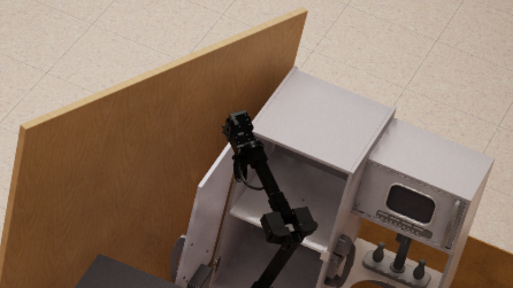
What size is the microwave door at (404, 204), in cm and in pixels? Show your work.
Actual size ≈ 23.7 cm
Edge pixels: (360, 186), (457, 226)
Size in pixels = √((457 - 360)² + (226 - 186)²) = 105 px
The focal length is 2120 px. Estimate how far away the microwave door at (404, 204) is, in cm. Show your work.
Distance from the camera = focal length × actual size / size in pixels = 2120 × 23.7 / 105 = 478.5 cm
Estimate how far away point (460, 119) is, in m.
6.328
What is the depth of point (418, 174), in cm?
470.1
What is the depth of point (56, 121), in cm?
433.6
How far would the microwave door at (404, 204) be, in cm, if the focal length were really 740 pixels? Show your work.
Distance from the camera = focal length × actual size / size in pixels = 740 × 23.7 / 105 = 167.0 cm
